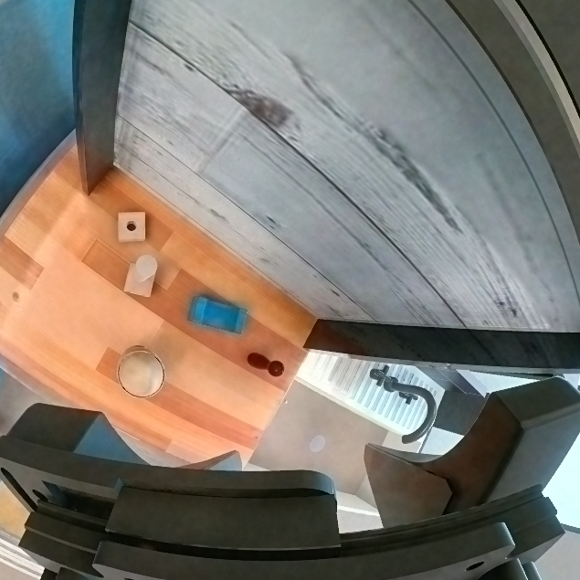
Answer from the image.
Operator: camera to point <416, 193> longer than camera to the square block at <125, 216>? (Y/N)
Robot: N
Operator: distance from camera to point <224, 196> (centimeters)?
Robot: approximately 26.8 centimeters
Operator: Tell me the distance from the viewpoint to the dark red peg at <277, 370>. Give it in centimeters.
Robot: approximately 33.8 centimeters
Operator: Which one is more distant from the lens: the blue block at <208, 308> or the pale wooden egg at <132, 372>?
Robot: the blue block
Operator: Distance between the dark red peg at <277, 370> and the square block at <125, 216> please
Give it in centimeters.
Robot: approximately 22.9 centimeters
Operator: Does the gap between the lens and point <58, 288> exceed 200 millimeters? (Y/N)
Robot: Y
